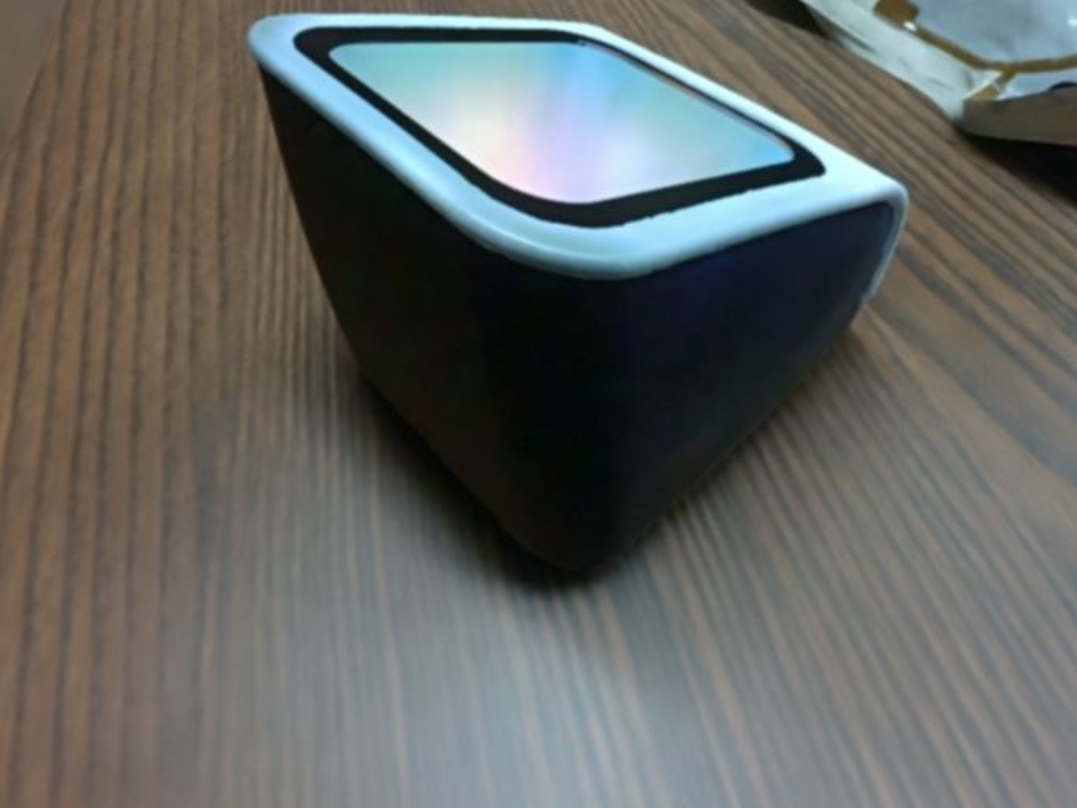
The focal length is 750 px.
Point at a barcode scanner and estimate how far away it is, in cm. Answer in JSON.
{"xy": [586, 194], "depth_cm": 17.1}
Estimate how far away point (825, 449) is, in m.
0.173
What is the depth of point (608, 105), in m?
0.171
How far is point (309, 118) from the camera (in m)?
0.114
